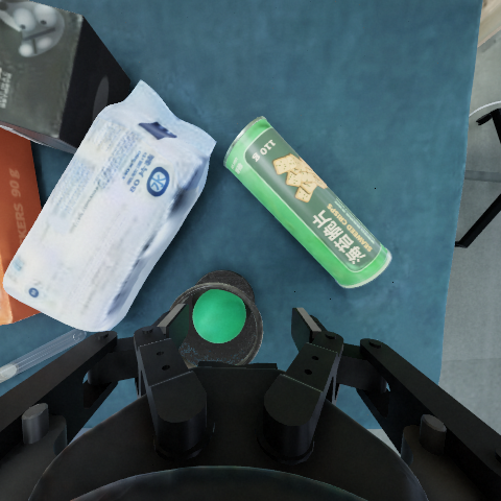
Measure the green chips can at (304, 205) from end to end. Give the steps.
Actual span ≈ 19.0 cm
Endpoints: (238, 134), (368, 274)
Span in pixels = √((368 - 238)² + (274 - 134)²) = 191 px
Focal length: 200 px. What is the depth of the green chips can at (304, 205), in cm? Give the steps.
Distance from the camera = focal length · actual span / span in pixels = 200 · 19.0 / 191 = 19.9 cm
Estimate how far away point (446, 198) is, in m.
0.260
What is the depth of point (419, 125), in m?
0.252
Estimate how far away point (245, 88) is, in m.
0.247
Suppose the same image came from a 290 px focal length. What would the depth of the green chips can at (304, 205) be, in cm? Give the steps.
Distance from the camera = focal length · actual span / span in pixels = 290 · 19.0 / 191 = 28.8 cm
